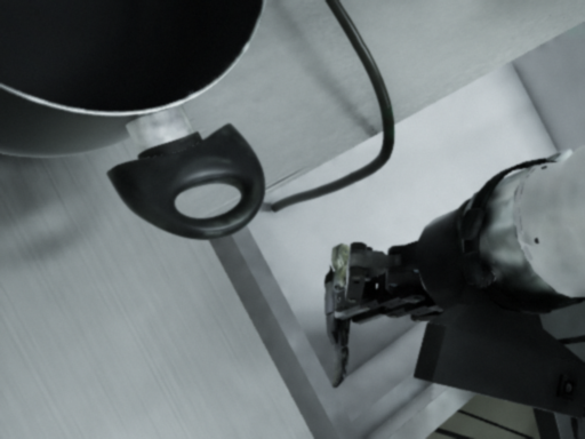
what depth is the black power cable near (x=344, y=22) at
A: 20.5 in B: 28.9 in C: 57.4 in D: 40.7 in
B: 28.9 in
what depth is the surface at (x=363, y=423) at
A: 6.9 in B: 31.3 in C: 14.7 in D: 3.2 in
B: 31.3 in
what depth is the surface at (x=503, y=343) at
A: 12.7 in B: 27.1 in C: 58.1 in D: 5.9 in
B: 27.1 in
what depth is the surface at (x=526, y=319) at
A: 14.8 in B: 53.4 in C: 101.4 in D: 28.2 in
D: 28.2 in
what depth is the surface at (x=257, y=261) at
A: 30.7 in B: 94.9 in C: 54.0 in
A: 30.7 in
